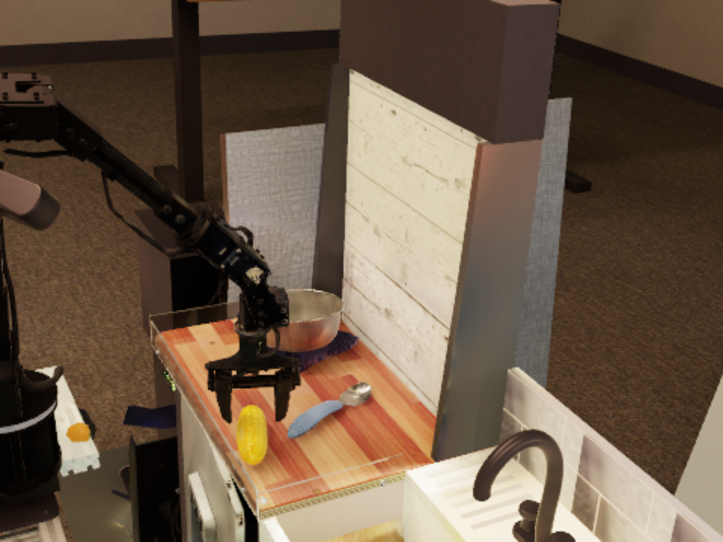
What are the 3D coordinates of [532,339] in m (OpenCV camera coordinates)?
(0.287, 0.115, 1.632)

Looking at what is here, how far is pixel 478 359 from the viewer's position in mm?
1001

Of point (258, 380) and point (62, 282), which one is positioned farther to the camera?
point (62, 282)

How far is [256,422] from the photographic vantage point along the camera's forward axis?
40.77 inches

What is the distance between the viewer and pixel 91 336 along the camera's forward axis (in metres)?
2.320

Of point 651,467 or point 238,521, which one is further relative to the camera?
point 651,467

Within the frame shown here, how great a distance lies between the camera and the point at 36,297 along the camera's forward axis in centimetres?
249.3

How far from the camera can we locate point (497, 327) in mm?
996

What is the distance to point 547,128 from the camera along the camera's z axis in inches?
58.91

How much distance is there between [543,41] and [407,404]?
0.458m

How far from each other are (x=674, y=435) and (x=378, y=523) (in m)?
1.186

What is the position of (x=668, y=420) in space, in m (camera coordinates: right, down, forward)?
(0.659, 0.322, 2.081)

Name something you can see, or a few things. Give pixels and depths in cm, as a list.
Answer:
- yellow corn cob [250,446]: 100.0 cm
- blue handled metal spoon [314,416]: 107.7 cm

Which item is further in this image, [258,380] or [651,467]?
[651,467]

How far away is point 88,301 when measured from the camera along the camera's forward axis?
8.141ft

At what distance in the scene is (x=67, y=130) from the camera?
0.841 metres

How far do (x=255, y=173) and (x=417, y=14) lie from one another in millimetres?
385

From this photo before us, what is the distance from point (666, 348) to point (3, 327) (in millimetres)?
1829
